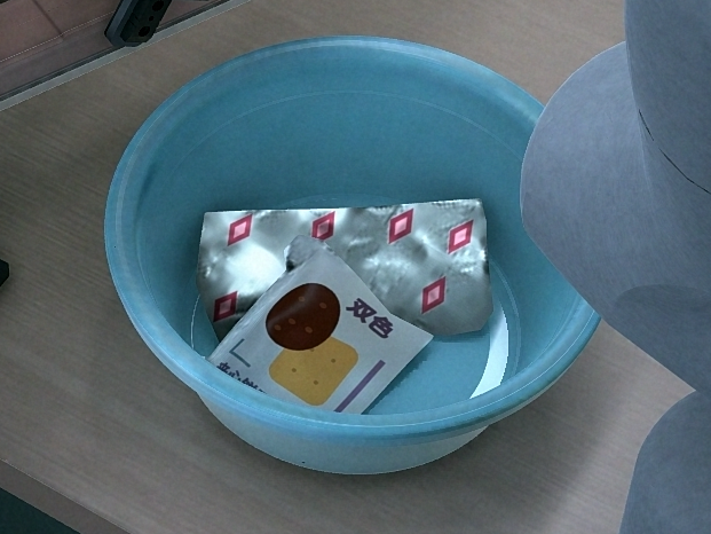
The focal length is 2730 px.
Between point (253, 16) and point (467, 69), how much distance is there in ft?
0.60

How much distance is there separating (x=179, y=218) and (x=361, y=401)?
0.13m

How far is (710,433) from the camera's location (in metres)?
1.05

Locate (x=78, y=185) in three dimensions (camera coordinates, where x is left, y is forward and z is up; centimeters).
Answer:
(14.5, 142.8, 4.3)

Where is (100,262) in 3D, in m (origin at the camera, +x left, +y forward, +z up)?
(0.131, 1.397, 0.002)

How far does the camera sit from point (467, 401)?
1245 millimetres

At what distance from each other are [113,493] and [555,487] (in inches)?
8.43

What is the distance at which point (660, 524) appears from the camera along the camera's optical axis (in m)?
1.05

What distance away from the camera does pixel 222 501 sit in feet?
4.30

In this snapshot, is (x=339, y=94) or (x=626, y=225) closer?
(x=626, y=225)

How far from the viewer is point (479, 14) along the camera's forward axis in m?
1.52

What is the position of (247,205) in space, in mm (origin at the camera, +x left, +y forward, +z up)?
(55, 1404, 32)

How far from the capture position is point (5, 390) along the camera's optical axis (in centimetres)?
134.5

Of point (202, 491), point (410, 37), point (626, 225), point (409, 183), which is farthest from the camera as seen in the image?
point (410, 37)

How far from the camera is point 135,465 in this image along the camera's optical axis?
52.04 inches

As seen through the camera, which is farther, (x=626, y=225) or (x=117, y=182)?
(x=117, y=182)

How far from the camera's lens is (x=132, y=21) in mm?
1351

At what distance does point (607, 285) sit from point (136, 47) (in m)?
0.48

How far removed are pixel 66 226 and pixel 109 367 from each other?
0.304 ft

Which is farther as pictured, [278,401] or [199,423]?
[199,423]

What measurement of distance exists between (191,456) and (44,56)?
0.21 m

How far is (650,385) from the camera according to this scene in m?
1.37

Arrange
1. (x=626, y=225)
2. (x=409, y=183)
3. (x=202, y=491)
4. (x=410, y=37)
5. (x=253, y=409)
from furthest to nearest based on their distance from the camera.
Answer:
1. (x=410, y=37)
2. (x=409, y=183)
3. (x=202, y=491)
4. (x=253, y=409)
5. (x=626, y=225)
